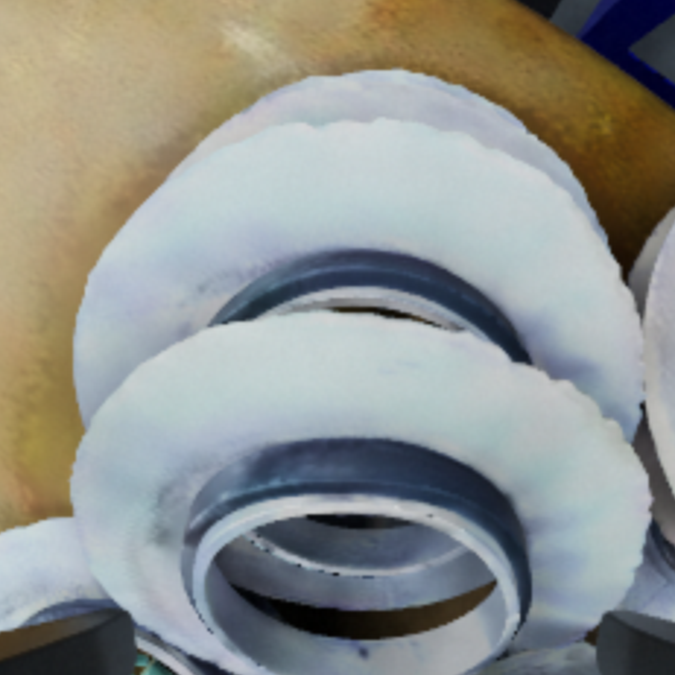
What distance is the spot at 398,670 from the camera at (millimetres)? I'd say 138 millimetres.
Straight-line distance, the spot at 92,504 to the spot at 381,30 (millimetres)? I'd say 129 millimetres.
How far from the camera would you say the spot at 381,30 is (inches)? I'd estimate 6 inches.
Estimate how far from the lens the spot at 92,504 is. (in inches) 5 inches or so.
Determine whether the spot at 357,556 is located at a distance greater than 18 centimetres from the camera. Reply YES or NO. NO
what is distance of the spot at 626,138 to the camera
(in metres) It's 0.16 metres away.
